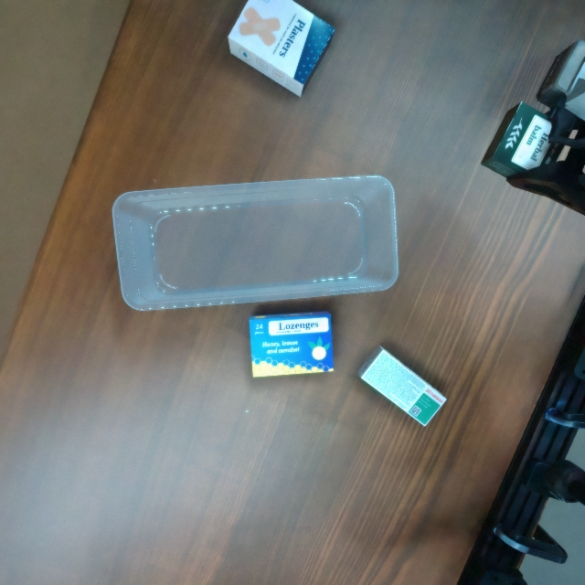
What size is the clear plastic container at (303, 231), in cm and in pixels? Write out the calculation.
True span ≈ 32.3 cm
Edges: (117, 252), (396, 231)
Apparent span = sqrt((396 - 117)^2 + (252 - 231)^2) = 280 px
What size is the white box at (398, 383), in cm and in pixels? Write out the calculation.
True span ≈ 12.2 cm
Edges: (367, 359), (435, 412)
Apparent span = sqrt((435 - 367)^2 + (412 - 359)^2) = 86 px
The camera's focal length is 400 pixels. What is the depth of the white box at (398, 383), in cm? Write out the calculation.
Distance from the camera = focal length * true span / apparent span = 400 * 12.2 / 86 = 56.7 cm
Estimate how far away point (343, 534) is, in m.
0.594
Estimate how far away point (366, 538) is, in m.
0.597
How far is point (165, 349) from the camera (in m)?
0.553
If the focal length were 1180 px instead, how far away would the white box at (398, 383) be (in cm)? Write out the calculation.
Distance from the camera = focal length * true span / apparent span = 1180 * 12.2 / 86 = 167.4 cm
